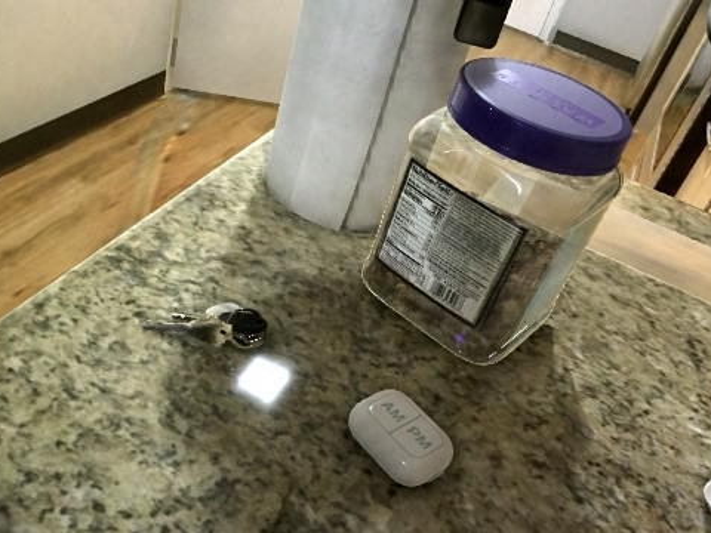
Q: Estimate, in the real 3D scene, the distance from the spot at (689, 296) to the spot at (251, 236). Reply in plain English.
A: Taking depth into account, the spot at (689, 296) and the spot at (251, 236) are 39.3 cm apart.
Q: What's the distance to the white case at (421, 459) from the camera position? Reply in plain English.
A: The distance from the camera to the white case at (421, 459) is 41.4 cm.
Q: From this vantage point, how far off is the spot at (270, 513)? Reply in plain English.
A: The spot at (270, 513) appears at a camera distance of 38.6 cm.
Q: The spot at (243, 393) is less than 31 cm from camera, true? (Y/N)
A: N
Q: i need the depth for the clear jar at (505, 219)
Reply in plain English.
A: The clear jar at (505, 219) appears at a camera distance of 45.6 cm.
